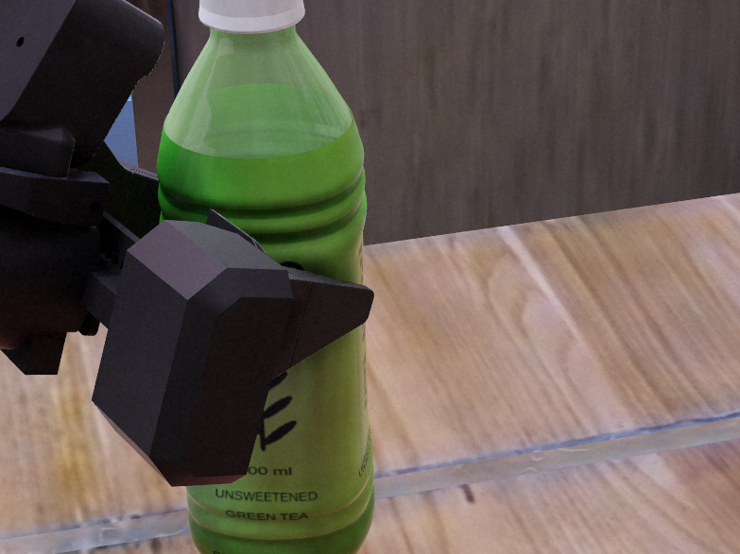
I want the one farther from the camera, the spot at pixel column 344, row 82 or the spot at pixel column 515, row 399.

the spot at pixel column 344, row 82

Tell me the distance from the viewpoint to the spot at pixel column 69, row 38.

17.6 inches

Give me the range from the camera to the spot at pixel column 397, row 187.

89.6 inches

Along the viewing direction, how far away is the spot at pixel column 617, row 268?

35.3 inches

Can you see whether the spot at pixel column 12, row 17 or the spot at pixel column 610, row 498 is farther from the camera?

the spot at pixel column 610, row 498

